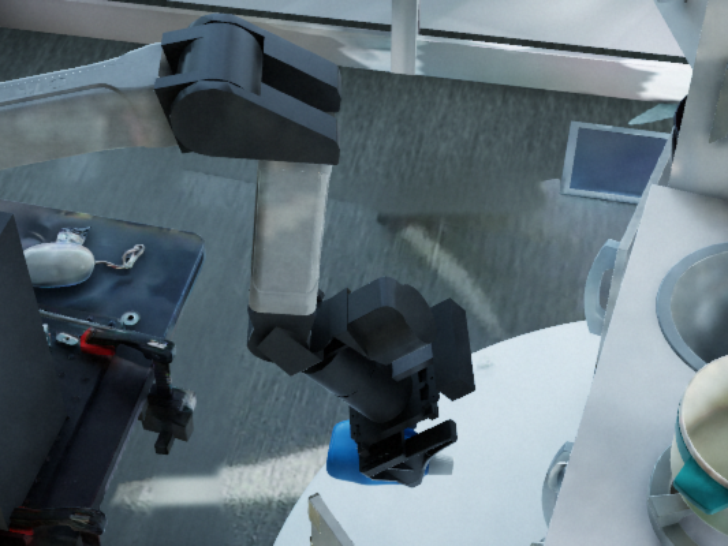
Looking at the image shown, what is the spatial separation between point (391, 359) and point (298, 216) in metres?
0.19

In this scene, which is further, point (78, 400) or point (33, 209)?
point (33, 209)

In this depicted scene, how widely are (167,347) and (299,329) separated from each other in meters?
0.29

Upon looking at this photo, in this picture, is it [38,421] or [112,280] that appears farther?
[112,280]

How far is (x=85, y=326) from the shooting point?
1.43 metres

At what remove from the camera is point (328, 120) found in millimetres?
975

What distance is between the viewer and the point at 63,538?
1.27 m

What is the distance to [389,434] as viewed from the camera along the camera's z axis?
4.071 feet

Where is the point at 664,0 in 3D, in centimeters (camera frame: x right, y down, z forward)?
(31.2, -28.3, 140.1)

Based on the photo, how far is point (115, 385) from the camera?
1392mm

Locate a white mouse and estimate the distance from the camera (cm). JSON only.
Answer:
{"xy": [47, 272], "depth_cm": 146.8}

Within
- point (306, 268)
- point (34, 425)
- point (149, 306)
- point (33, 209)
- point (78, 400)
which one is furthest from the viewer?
point (33, 209)

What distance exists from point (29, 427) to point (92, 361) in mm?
152

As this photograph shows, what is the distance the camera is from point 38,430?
1.28 metres

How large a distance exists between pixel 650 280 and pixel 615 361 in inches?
3.65

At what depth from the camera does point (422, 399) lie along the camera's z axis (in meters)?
1.23

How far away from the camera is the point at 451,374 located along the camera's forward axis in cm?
117.3

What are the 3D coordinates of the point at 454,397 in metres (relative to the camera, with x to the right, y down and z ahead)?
(0.079, 0.110, 1.187)
